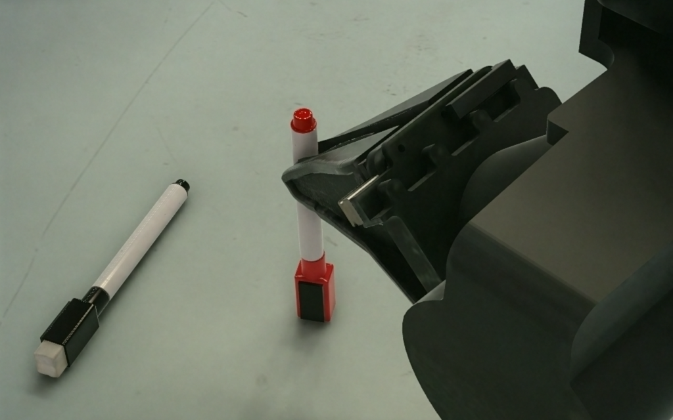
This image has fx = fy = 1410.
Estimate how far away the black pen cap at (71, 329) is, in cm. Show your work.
True span ≈ 4.2 cm
Endpoints: (40, 372), (101, 289)
Apparent span = √((101 - 40)² + (372 - 289)²) = 103 px
Depth = focal length · true span / apparent span = 1410 · 4.2 / 103 = 57.5 cm
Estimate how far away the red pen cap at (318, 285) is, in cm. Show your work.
True span ≈ 1.6 cm
Endpoints: (295, 287), (334, 285)
Apparent span = √((334 - 295)² + (287 - 285)²) = 39 px
Depth = focal length · true span / apparent span = 1410 · 1.6 / 39 = 57.8 cm
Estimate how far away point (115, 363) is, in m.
0.550
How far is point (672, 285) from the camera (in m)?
0.311
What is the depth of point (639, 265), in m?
0.292
